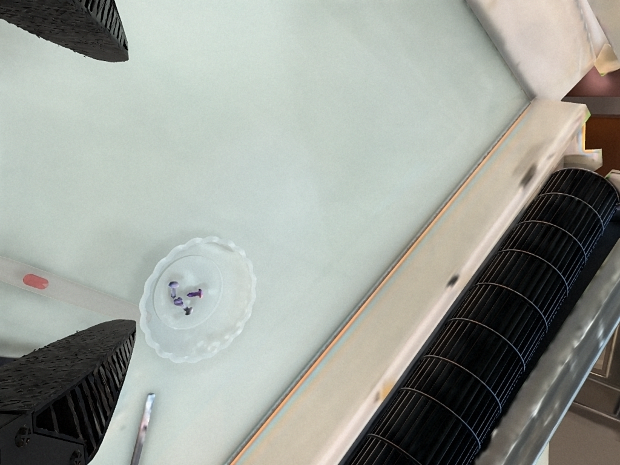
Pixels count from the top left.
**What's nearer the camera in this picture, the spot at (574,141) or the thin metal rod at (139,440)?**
In the comparison between the spot at (574,141) and the thin metal rod at (139,440), the closer to the camera is the thin metal rod at (139,440).

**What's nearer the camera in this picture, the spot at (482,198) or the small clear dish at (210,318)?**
In the comparison between the spot at (482,198) and the small clear dish at (210,318), the closer to the camera is the small clear dish at (210,318).

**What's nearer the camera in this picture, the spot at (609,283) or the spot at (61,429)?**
In the comparison between the spot at (609,283) and the spot at (61,429), the closer to the camera is the spot at (61,429).

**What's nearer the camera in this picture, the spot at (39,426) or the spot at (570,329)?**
In the comparison between the spot at (39,426) and the spot at (570,329), the closer to the camera is the spot at (39,426).

